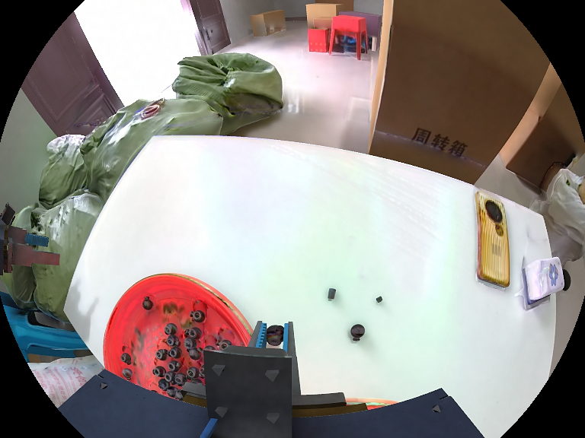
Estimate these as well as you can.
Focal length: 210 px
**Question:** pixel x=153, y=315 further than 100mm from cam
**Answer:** Yes

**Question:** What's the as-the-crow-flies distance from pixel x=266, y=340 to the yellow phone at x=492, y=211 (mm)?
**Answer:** 394mm

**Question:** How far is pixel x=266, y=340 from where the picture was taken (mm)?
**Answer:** 145mm

